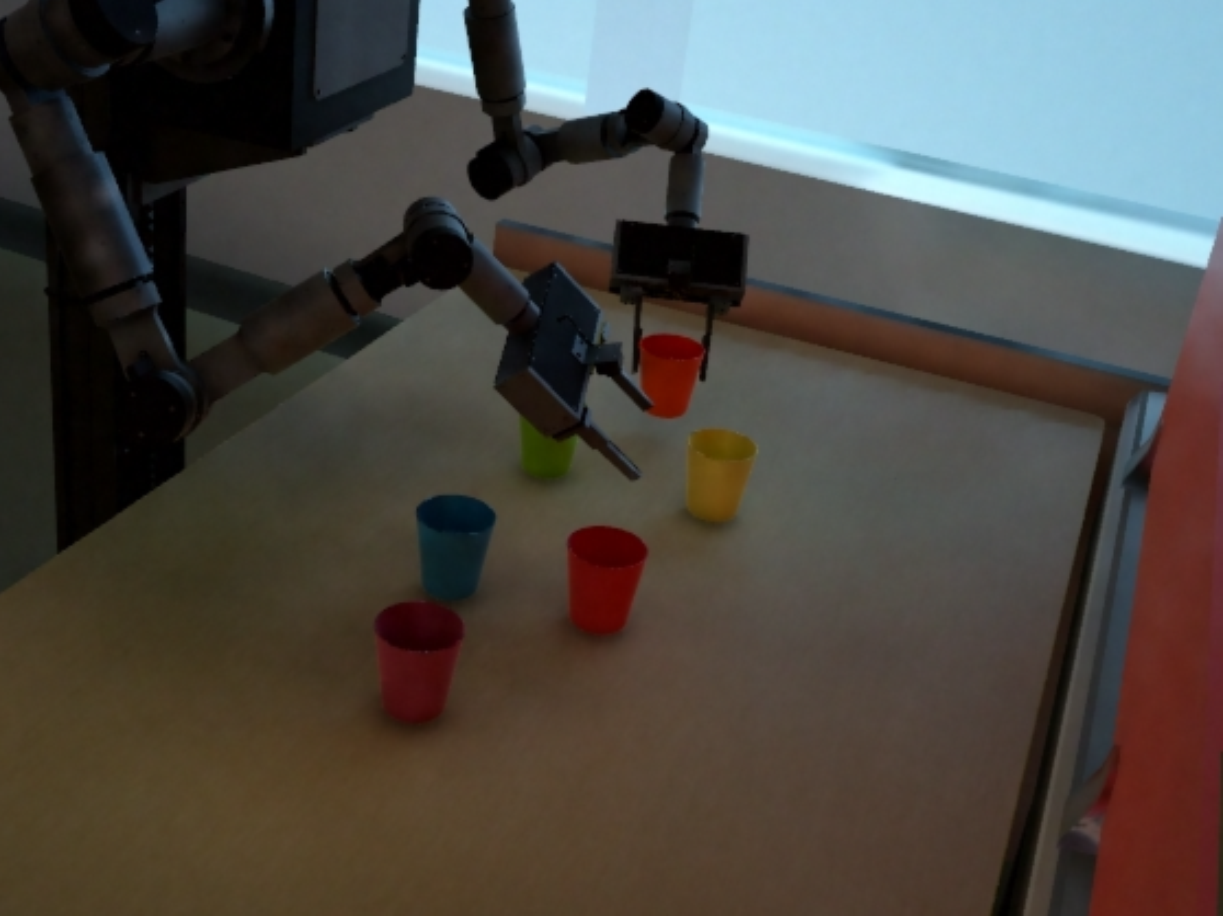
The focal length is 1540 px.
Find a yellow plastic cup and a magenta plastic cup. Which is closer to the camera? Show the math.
Yellow plastic cup: pixel (726, 461), depth ≈ 161.8 cm
Magenta plastic cup: pixel (428, 638), depth ≈ 133.0 cm
Depths: 133.0 < 161.8
Answer: magenta plastic cup
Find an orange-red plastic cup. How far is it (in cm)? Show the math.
Pixel: (663, 371)
Edge pixels: (672, 335), (672, 418)
Size in pixels = 418 − 335 = 83 px
Physical size ≈ 10.3 cm
Depth = focal length × physical size ÷ size in pixels = 1540 × 10.3 ÷ 83 = 191.1 cm
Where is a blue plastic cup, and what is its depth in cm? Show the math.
Pixel: (467, 518)
Edge pixels: (455, 495), (455, 599)
Size in pixels = 599 − 495 = 104 px
Physical size ≈ 10.2 cm
Depth = focal length × physical size ÷ size in pixels = 1540 × 10.2 ÷ 104 = 151.0 cm
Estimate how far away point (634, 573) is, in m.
1.42
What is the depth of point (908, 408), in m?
1.99
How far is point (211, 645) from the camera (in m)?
1.38
